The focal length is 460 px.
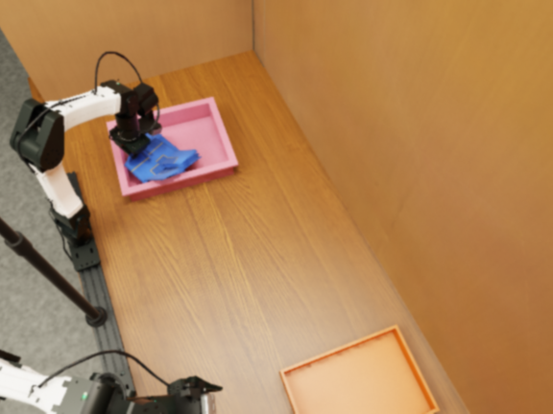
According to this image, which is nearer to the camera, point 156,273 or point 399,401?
point 399,401

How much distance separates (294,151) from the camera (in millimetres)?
1510

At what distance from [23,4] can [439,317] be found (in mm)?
1378

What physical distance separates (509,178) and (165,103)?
1.191m

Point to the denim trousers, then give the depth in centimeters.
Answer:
[165, 158], 141.2 centimeters

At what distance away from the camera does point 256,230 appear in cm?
136.7

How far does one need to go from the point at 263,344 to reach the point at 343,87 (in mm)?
695

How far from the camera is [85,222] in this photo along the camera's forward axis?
4.014 ft

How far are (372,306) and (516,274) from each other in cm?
52.2

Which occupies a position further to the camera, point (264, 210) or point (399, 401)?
point (264, 210)

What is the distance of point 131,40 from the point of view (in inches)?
58.80

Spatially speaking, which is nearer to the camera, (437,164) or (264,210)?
(437,164)

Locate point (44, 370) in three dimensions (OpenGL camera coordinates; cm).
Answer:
(-94.1, -66.4, -186.5)

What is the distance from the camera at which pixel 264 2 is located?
4.763 ft

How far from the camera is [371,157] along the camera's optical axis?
1.148 meters

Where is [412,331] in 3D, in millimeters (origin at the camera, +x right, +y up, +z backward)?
(366, -334, -1234)

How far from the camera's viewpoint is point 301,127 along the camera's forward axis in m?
1.546

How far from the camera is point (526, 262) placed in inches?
29.79
